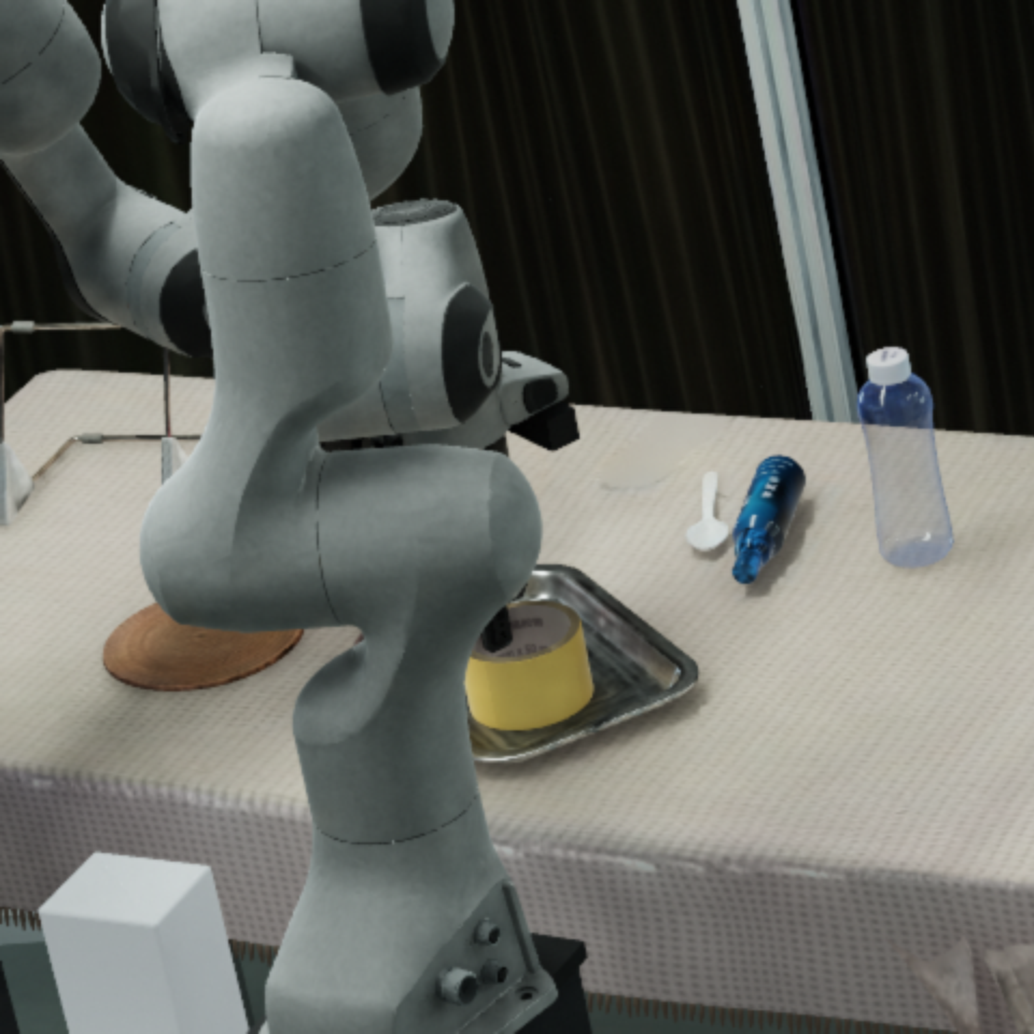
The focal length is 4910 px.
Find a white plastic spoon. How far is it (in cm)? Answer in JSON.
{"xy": [705, 533], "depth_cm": 376.5}
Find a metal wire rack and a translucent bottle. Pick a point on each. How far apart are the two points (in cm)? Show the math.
Metal wire rack: at (9, 464), depth ≈ 397.5 cm
Translucent bottle: at (914, 505), depth ≈ 363.8 cm
Offset across the image ≈ 71.8 cm
Depth offset = 397.5 - 363.8 = 33.7 cm
Distance = sqrt(offset across the image^2 + depth offset^2) = sqrt(71.8^2 + 33.7^2) = 79.3 cm
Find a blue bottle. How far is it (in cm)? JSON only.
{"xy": [765, 507], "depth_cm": 370.7}
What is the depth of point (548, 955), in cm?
324.4
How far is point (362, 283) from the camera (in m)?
3.00
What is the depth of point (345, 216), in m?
2.99
